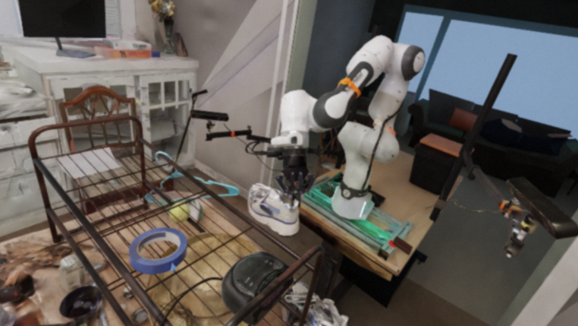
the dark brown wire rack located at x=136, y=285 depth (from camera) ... 55.6 centimetres
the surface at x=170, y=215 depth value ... 94.2 centimetres
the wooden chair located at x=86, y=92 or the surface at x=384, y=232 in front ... the surface at x=384, y=232
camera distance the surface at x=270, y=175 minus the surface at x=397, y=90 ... 138.4 centimetres
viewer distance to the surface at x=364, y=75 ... 83.0 centimetres
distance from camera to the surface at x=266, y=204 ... 87.0 centimetres
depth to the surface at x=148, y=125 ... 242.2 centimetres
